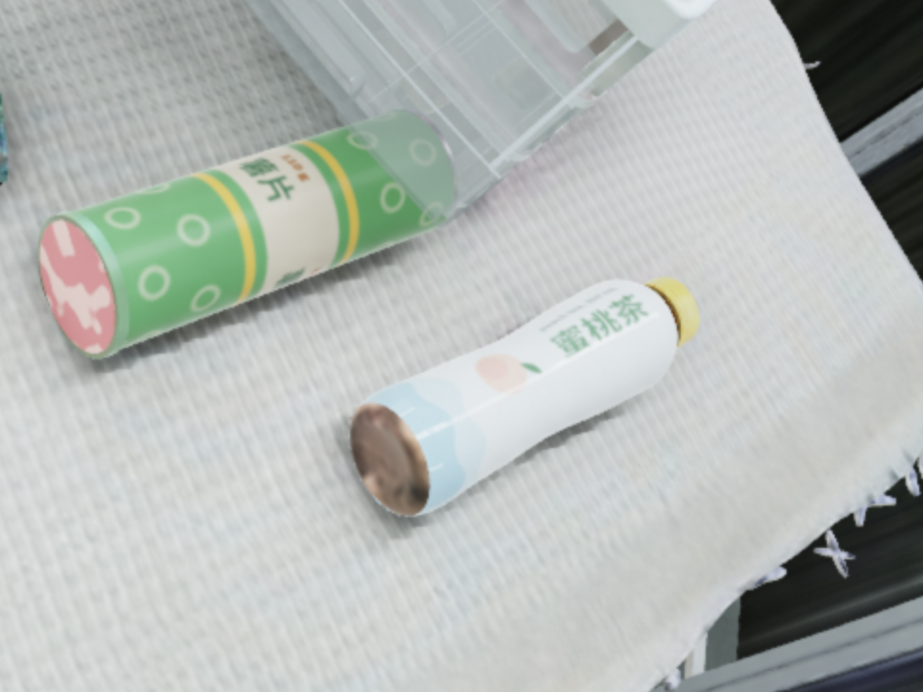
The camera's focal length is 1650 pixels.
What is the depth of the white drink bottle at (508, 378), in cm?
81.0
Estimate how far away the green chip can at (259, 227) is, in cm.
78.9
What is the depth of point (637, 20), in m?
0.78
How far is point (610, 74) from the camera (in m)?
0.81
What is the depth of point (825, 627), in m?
1.52
